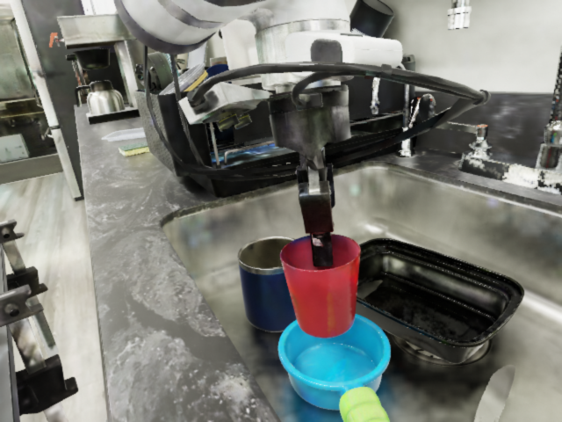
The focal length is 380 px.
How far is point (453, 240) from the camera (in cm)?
58.0
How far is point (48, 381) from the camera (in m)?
0.391
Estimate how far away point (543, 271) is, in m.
0.468
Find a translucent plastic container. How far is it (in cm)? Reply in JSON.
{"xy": [137, 132], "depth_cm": 131.4}
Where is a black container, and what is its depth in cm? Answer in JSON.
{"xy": [458, 316], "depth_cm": 48.9}
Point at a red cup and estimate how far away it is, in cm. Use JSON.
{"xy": [311, 295], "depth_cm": 34.5}
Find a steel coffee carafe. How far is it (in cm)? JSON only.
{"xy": [101, 105], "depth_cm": 175.6}
